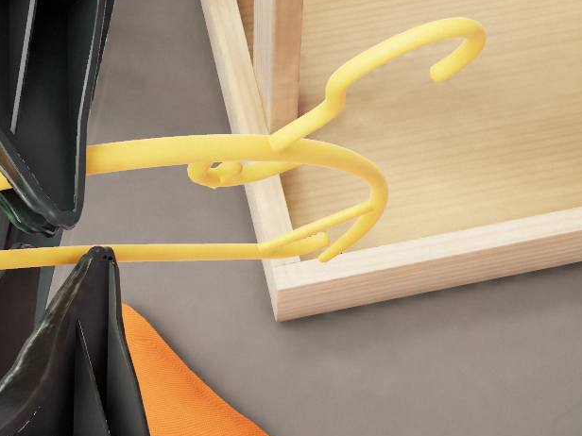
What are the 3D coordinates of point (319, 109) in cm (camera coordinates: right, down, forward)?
(1.0, -3.7, 64.0)

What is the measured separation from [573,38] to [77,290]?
0.589 meters

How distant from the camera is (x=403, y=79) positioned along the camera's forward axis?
3.831 feet

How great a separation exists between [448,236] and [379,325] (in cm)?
7.3

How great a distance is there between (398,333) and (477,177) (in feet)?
0.358

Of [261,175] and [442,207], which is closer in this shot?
[261,175]

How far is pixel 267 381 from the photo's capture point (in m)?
1.099

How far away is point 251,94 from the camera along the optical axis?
111.9cm

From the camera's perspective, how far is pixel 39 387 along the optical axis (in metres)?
0.635

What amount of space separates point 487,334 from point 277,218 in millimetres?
146

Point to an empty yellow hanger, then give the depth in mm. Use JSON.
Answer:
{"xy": [132, 155], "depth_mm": 597}

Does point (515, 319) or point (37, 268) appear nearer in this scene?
point (37, 268)

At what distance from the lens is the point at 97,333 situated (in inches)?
26.92

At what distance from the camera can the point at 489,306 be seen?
3.682ft

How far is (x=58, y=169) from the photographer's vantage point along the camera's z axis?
0.573 metres

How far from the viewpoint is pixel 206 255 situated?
2.505 ft

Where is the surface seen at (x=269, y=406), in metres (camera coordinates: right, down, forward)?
(-0.012, 0.110, 1.093)
